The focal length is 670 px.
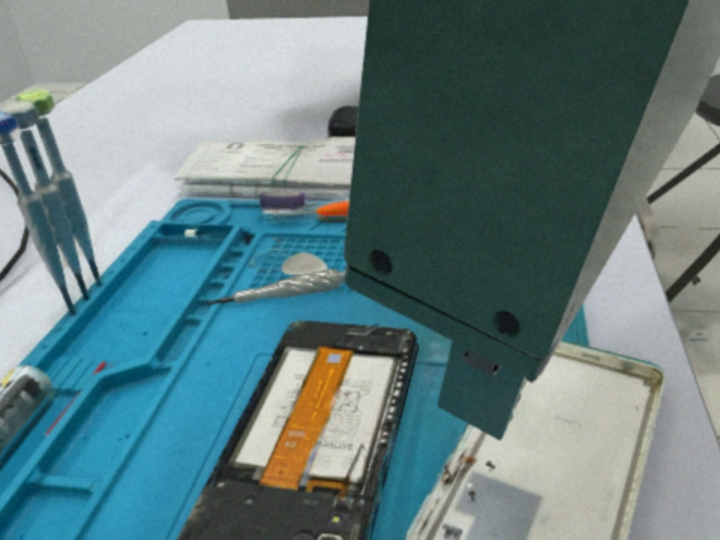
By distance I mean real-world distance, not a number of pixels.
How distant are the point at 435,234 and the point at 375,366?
23.7 cm

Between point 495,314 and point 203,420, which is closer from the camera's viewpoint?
point 495,314

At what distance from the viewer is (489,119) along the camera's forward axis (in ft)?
0.326

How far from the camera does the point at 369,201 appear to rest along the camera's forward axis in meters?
0.121

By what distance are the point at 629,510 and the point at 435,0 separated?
0.789ft

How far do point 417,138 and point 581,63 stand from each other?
0.097 ft

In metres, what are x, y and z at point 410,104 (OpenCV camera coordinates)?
(0.008, -0.026, 0.106)

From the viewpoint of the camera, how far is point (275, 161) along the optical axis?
1.842ft

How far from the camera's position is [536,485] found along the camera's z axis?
28.4cm

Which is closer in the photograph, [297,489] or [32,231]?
[297,489]

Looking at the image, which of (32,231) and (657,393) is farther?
(32,231)

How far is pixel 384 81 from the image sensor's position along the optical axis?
0.107 meters

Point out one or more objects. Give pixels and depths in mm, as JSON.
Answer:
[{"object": "silver screwdriver", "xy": [317, 281], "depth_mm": 416}]

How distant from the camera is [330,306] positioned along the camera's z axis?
1.342 ft

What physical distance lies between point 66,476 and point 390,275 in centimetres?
25.2

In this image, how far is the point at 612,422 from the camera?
0.309 metres

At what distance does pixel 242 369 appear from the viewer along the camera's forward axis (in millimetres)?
367

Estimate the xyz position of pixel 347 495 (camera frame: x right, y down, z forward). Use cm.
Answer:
(-0.5, 9.4, 28.0)
